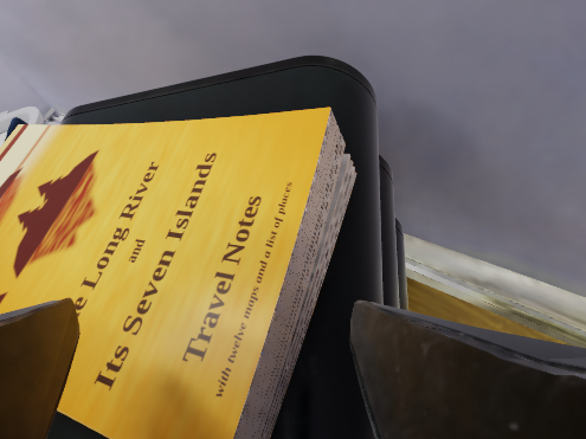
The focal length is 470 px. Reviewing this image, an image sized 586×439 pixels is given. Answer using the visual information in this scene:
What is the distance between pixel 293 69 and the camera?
219 millimetres

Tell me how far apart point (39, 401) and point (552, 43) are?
217 mm

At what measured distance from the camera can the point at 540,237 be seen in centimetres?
30.4

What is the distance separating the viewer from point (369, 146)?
0.685 feet

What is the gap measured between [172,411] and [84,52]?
1.442 feet

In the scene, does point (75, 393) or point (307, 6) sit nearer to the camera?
point (75, 393)

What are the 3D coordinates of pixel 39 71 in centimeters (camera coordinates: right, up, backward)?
(-34.3, 20.0, -57.3)

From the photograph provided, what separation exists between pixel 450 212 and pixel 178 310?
24.4cm

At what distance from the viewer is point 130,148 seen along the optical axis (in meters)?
0.18

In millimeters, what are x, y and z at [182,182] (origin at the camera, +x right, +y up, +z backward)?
(-39, 13, -157)

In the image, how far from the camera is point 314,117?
0.475 ft

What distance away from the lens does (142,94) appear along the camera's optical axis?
0.809ft

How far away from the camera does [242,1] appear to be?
269mm

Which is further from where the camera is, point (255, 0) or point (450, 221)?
point (450, 221)

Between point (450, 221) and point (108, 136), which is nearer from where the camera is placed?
point (108, 136)

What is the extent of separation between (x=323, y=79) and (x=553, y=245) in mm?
181

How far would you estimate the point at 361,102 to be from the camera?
0.715 feet
